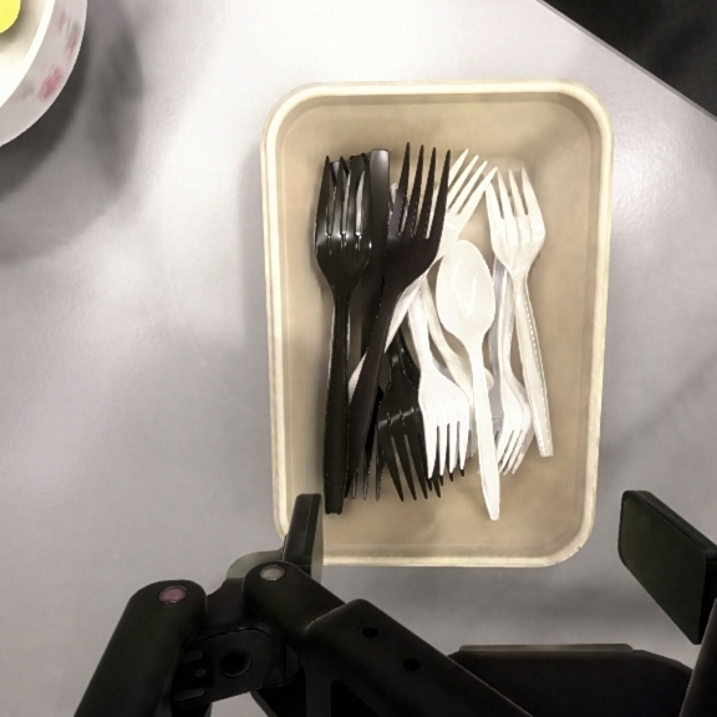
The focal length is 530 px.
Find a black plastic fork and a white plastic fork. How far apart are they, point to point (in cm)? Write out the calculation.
Black plastic fork: pixel (339, 257), depth ≈ 25.3 cm
White plastic fork: pixel (512, 243), depth ≈ 25.9 cm
Gap across the image ≈ 8.4 cm
Depth gap = 25.9 - 25.3 = 0.6 cm
Straight-line distance = √(gap across the image² + depth gap²) = √(8.4² + 0.6²) = 8.4 cm
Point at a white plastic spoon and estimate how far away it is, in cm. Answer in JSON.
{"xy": [467, 276], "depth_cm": 28.0}
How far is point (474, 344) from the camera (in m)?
0.27
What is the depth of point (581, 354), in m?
0.25
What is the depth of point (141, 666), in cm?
8.3
